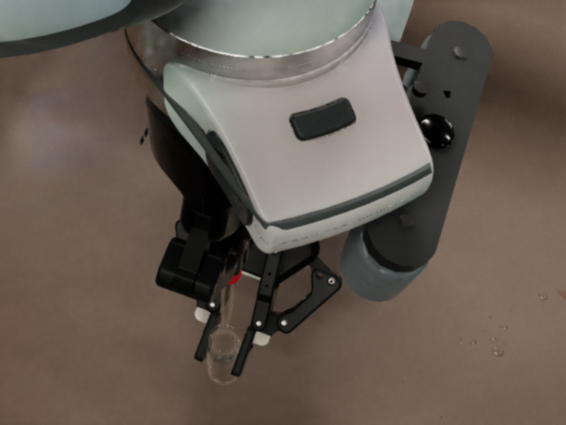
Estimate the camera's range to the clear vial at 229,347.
about 62.5 cm
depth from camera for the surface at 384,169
about 25.0 cm
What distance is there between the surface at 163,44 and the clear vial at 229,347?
about 41.4 cm
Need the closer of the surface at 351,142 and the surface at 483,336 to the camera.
the surface at 351,142
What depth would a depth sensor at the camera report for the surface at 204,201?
about 33.1 cm
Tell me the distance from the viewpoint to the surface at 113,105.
about 79.8 cm
